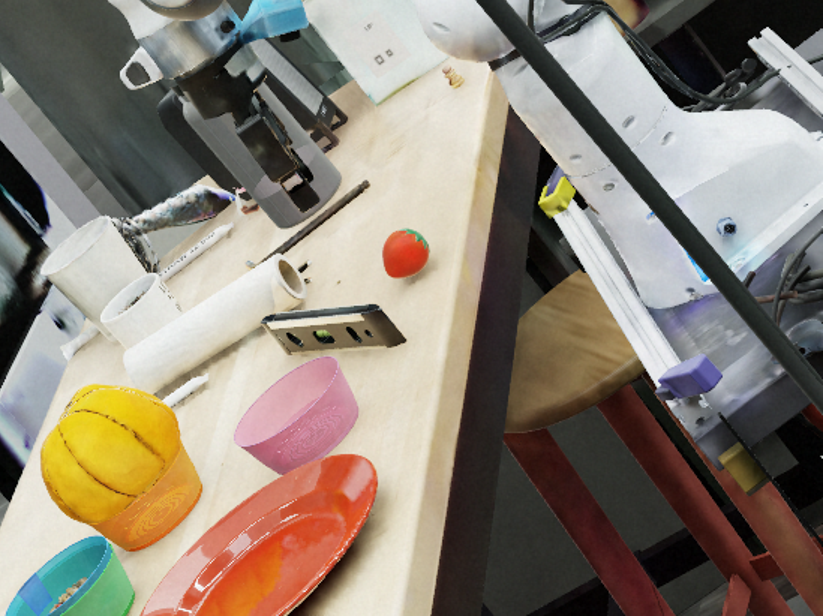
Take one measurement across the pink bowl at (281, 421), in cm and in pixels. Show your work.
Physical span ≈ 10.8 cm
Opposite edges: (259, 459), (344, 374)
Apparent span = sqrt((344 - 259)^2 + (459 - 374)^2) = 120 px
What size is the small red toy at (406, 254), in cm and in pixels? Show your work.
Physical span ≈ 4.7 cm
Opposite edges: (406, 228), (406, 276)
Apparent span = 276 - 228 = 48 px
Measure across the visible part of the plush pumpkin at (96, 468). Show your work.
Physical span ≈ 13.6 cm
Opposite edges: (66, 514), (147, 392)
Apparent span = sqrt((147 - 66)^2 + (514 - 392)^2) = 146 px
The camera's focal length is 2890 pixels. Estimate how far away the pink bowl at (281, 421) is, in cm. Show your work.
Distance = focal length * physical span / apparent span = 2890 * 10.8 / 120 = 260.1 cm
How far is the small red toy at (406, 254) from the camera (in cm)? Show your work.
Distance = focal length * physical span / apparent span = 2890 * 4.7 / 48 = 283.0 cm
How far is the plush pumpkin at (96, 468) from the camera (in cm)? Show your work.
Distance = focal length * physical span / apparent span = 2890 * 13.6 / 146 = 269.2 cm
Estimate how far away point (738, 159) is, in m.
2.450
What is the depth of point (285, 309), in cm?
294.4
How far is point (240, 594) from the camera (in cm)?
243.3
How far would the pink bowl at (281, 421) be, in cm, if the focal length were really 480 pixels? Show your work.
Distance = focal length * physical span / apparent span = 480 * 10.8 / 120 = 43.2 cm
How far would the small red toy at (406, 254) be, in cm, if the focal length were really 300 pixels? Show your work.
Distance = focal length * physical span / apparent span = 300 * 4.7 / 48 = 29.4 cm
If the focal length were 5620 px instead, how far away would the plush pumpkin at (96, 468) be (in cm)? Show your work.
Distance = focal length * physical span / apparent span = 5620 * 13.6 / 146 = 523.5 cm
